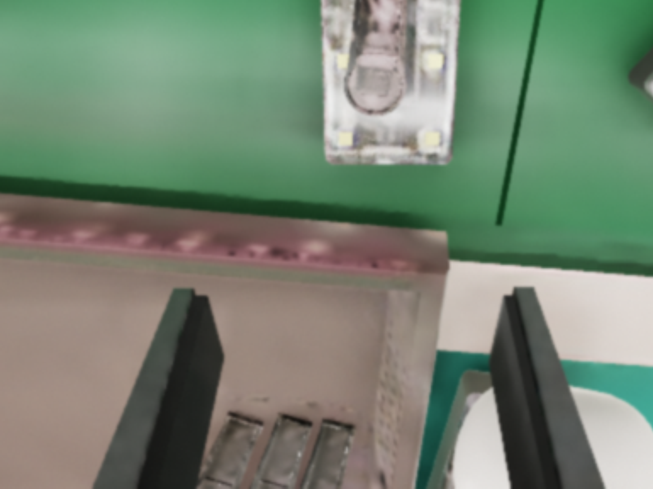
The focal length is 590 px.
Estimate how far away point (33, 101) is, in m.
0.216
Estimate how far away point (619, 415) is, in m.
0.176
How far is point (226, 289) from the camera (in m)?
0.225
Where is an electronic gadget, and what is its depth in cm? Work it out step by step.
Pixel: (426, 39)
Edge pixels: (322, 21), (459, 21)
Span in the image = 459 - 322 = 137 px
Physical span ≈ 4.3 cm
Depth = focal length × physical span / span in the image = 590 × 4.3 / 137 = 18.5 cm
